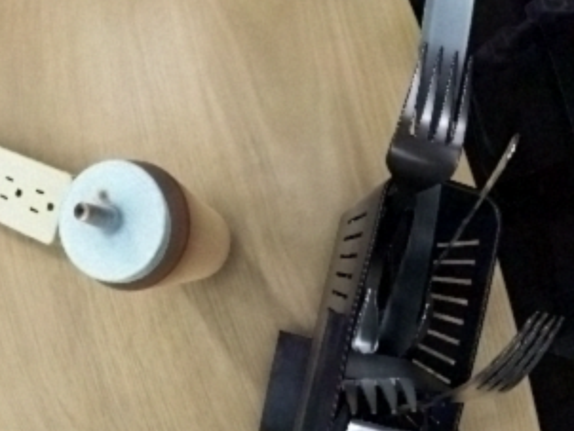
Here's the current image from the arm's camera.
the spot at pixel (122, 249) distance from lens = 5 inches
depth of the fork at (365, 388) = 5 inches
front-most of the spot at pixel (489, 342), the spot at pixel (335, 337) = The spot at pixel (335, 337)
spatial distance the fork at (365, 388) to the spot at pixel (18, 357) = 11 inches
